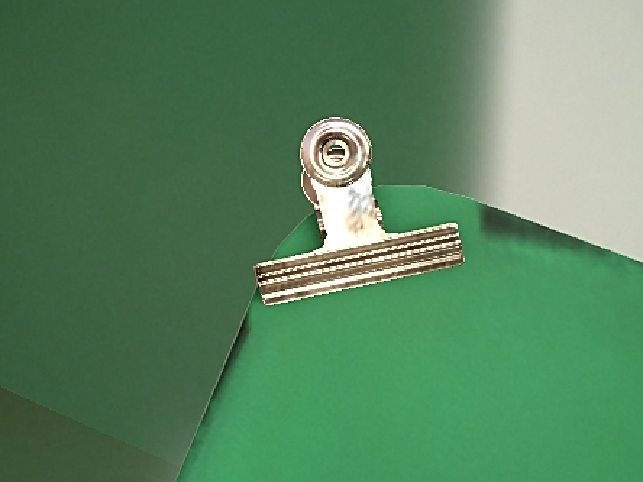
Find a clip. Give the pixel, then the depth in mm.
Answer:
(346, 256), 1260 mm

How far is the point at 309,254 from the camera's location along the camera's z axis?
125.9 centimetres

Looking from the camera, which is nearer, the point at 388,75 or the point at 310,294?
the point at 310,294

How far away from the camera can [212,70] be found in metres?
2.127

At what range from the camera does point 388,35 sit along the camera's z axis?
83.90 inches

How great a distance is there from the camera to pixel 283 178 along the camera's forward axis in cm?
210.8

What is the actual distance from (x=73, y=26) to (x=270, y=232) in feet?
0.598

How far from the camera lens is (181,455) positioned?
206.5 cm

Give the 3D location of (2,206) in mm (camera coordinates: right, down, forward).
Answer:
(-197, -21, 2107)

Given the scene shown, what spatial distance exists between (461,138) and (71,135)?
0.242 m

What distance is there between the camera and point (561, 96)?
2119 mm

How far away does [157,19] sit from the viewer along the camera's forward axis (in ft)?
7.010

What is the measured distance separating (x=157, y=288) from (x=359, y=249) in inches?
33.09

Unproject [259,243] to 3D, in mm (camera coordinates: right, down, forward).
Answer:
(-38, 2, 2098)

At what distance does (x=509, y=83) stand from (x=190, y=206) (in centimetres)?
21.2

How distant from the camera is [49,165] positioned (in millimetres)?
2113

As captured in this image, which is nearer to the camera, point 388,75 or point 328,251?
point 328,251
